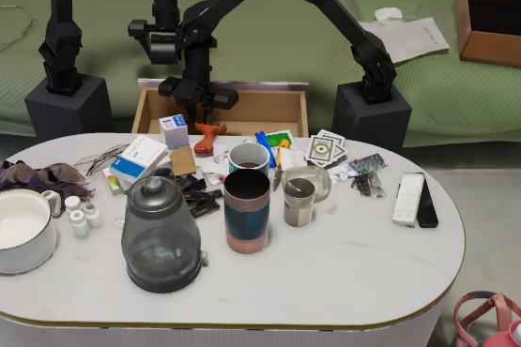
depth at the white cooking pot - 103.4 centimetres
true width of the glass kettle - 13.0 centimetres
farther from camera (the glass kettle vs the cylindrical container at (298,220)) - The cylindrical container
